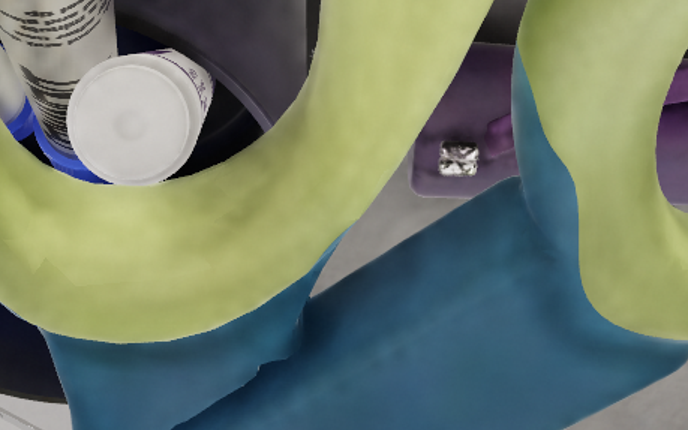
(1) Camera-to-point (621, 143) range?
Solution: about 74 millimetres
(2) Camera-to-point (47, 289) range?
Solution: about 80 millimetres
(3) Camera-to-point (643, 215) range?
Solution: about 78 millimetres
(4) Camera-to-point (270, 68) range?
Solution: about 211 millimetres
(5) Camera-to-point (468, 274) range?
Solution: about 85 millimetres
